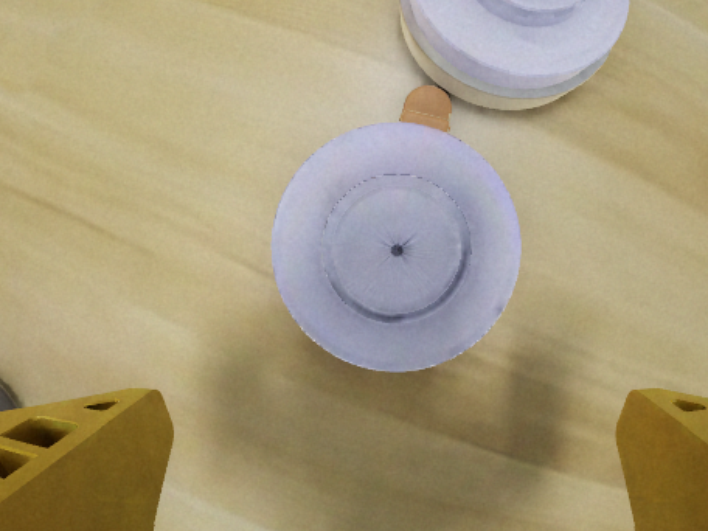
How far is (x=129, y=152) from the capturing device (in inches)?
8.07

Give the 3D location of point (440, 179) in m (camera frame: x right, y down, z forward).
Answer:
(0.027, -0.027, 0.151)

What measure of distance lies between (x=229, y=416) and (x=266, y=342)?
0.039 m

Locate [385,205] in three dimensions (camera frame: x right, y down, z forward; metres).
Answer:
(0.009, -0.016, 0.135)

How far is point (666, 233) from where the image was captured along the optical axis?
189 millimetres

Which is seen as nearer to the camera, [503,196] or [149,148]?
[503,196]

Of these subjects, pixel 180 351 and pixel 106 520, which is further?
pixel 180 351

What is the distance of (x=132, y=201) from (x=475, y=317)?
0.503 ft

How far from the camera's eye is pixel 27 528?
52 millimetres

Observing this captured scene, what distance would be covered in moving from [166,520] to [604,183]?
25.9cm

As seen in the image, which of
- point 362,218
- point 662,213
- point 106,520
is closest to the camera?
point 106,520

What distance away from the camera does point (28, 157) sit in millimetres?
210

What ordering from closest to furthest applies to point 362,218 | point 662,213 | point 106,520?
1. point 106,520
2. point 362,218
3. point 662,213

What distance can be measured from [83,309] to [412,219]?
6.57 inches

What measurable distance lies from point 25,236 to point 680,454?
266mm

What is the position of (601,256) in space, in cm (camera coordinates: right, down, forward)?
(10.4, -0.3, 19.3)

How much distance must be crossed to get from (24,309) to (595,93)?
0.947 feet

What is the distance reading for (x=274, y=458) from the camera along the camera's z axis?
0.209 meters

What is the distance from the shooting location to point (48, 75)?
0.206m

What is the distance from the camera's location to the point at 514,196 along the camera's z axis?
0.194m

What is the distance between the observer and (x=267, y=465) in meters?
0.210

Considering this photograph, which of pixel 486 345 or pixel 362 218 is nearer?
pixel 362 218

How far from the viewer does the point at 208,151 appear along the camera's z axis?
7.96 inches
